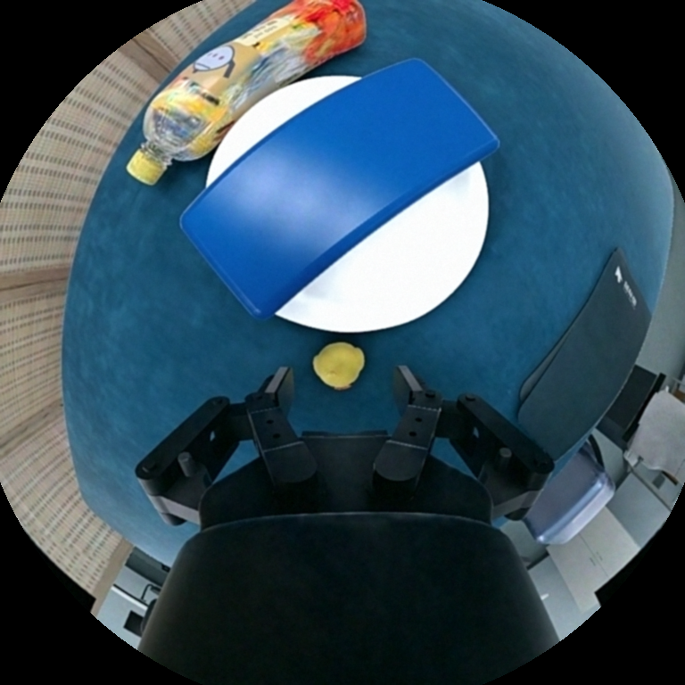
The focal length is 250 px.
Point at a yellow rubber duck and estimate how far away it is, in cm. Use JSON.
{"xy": [343, 362], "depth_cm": 16.6}
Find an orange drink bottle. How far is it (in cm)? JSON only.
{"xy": [235, 81], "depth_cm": 9.1}
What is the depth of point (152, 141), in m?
0.098
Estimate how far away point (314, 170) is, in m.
0.108
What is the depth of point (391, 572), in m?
0.019
